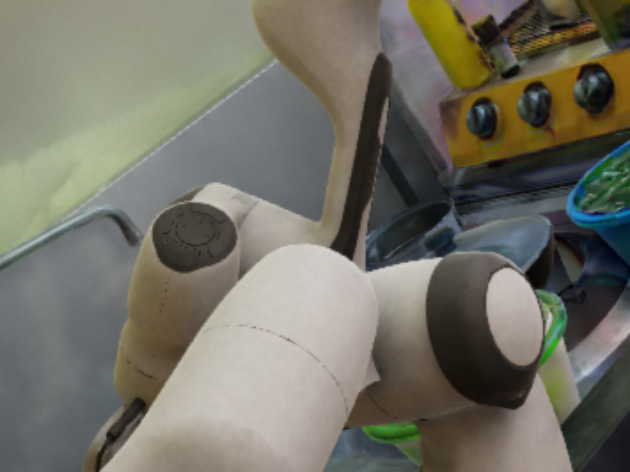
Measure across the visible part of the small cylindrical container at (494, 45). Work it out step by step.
Actual size ≈ 9.8 cm
Endpoints: (479, 18), (512, 77)
Size in the image = √((512 - 479)² + (77 - 18)²) = 68 px
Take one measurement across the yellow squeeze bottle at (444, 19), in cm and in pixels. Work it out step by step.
Actual size ≈ 6.2 cm
Endpoints: (422, 33), (459, 11)
Size in the image = √((459 - 422)² + (33 - 11)²) = 43 px
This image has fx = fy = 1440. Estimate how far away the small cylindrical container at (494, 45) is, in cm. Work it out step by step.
Distance = focal length × actual size / size in the image = 1440 × 9.8 / 68 = 207.5 cm
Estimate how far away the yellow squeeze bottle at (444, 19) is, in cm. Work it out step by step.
Distance = focal length × actual size / size in the image = 1440 × 6.2 / 43 = 207.6 cm
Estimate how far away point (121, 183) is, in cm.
190.5
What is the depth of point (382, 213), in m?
2.163
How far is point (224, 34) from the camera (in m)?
2.096
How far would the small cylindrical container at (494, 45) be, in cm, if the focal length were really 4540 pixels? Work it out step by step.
Distance = focal length × actual size / size in the image = 4540 × 9.8 / 68 = 654.3 cm
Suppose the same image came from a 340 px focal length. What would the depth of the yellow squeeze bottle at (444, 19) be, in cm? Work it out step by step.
Distance = focal length × actual size / size in the image = 340 × 6.2 / 43 = 49.0 cm
